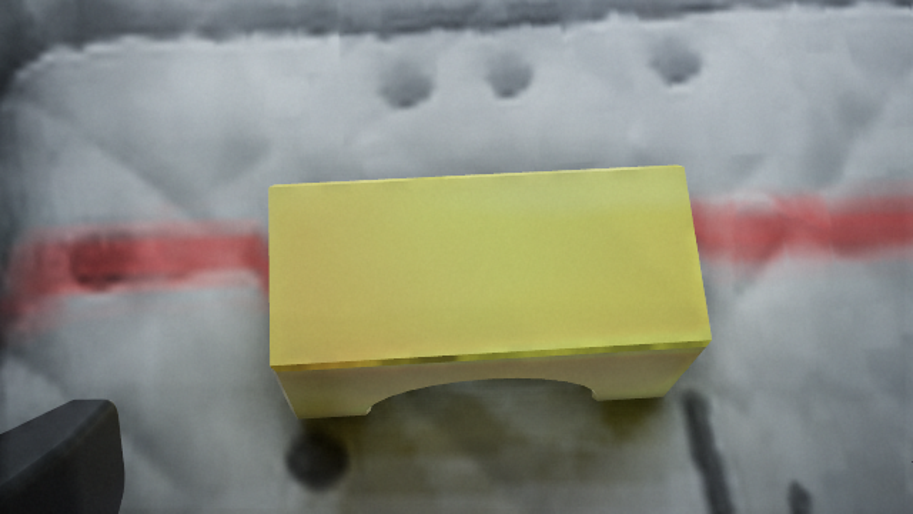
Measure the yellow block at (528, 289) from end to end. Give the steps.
Real size ≈ 5.8 cm
Edge pixels: (269, 302), (701, 281)
Size in the image = sqrt((701 - 269)^2 + (302 - 281)^2) = 433 px
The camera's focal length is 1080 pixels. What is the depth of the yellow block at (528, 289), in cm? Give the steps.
Distance = focal length * real size / size in the image = 1080 * 5.8 / 433 = 14.5 cm
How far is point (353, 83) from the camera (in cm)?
19.0
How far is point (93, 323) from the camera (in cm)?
17.4
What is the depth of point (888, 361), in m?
0.175
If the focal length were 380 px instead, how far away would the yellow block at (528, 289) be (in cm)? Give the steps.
Distance = focal length * real size / size in the image = 380 * 5.8 / 433 = 5.1 cm
